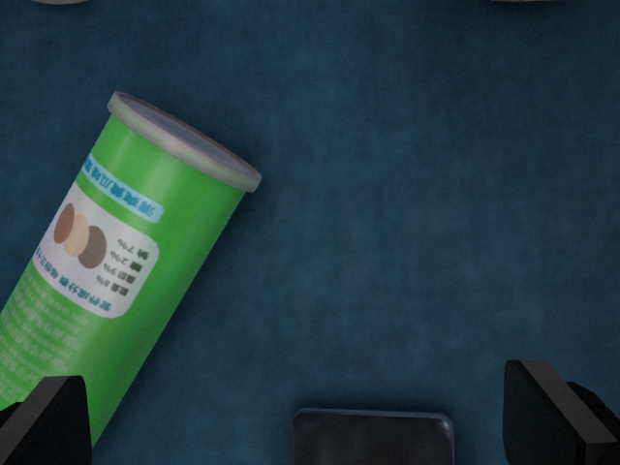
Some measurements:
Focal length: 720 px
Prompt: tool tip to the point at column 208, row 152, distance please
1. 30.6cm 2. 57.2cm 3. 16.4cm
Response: 3

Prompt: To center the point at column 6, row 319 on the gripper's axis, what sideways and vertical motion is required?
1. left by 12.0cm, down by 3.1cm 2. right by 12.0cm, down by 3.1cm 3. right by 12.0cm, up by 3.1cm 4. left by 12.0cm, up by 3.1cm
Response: 1

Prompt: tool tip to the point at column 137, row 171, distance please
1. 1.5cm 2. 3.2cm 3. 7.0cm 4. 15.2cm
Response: 4

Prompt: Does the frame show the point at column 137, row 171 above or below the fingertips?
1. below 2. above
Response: 2

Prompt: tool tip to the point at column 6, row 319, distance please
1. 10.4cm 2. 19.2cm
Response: 2

